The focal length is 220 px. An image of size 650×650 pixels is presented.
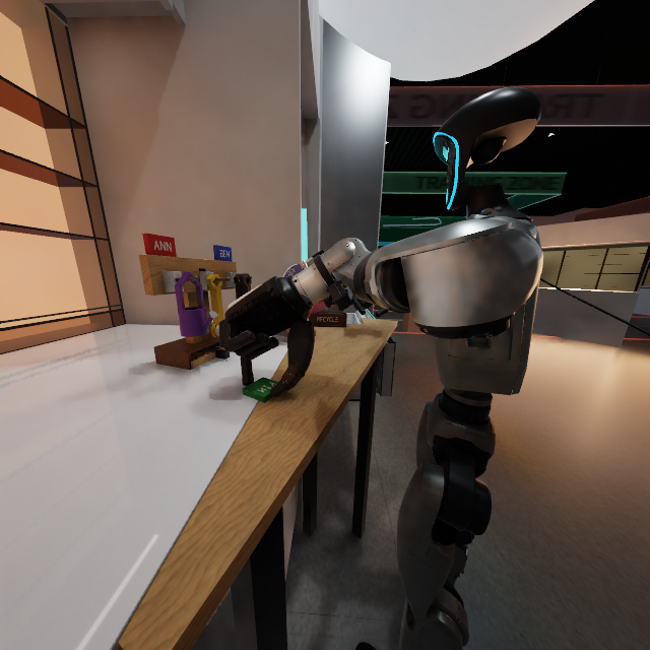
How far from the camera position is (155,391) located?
13.07 inches

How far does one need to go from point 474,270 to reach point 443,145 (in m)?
0.39

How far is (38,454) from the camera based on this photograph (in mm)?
216

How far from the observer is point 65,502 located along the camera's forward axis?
172 millimetres

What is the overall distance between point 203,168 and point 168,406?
26.29 inches

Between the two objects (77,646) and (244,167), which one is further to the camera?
(244,167)

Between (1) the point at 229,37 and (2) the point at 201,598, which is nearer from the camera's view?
(2) the point at 201,598

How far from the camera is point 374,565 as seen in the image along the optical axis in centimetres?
78.9

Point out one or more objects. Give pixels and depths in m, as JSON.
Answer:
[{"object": "watering can", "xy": [190, 327], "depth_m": 0.351}, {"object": "green plate", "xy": [266, 384], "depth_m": 0.338}, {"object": "work table", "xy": [286, 436], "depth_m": 0.245}]

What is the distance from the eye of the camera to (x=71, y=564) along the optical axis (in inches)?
5.35

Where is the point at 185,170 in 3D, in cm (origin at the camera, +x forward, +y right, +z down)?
(62.7, -40.5, -45.0)

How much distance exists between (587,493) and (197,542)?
1.80 metres

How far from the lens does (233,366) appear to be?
1.401 ft

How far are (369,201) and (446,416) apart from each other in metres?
1.44

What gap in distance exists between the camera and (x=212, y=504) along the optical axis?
17.2 centimetres

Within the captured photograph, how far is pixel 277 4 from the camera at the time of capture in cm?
53.5

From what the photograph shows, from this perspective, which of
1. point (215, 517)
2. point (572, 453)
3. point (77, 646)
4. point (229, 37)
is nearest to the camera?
point (77, 646)

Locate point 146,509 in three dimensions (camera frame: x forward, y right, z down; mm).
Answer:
(168, -139, 143)
